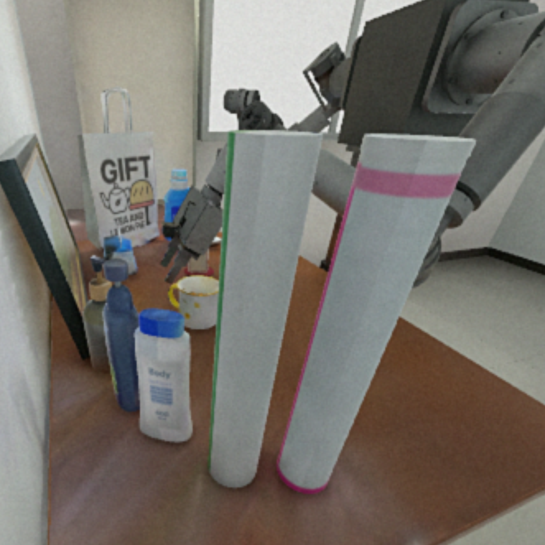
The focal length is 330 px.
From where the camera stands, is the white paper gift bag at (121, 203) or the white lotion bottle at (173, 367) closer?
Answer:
The white lotion bottle.
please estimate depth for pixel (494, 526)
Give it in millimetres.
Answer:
1187 mm.
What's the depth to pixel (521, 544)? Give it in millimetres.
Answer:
1147 mm.
